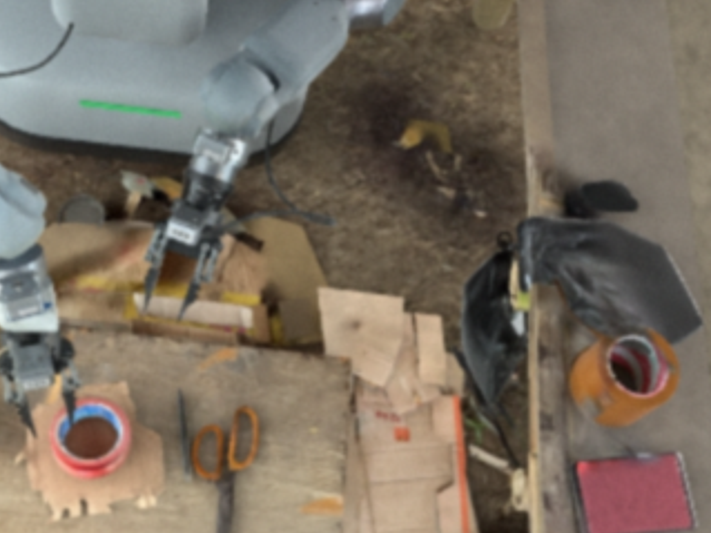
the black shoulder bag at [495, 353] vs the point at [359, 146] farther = point at [359, 146]
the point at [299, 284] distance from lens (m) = 1.89
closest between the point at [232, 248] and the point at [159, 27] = point at [159, 27]
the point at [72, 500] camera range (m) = 1.40
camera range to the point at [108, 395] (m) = 1.46
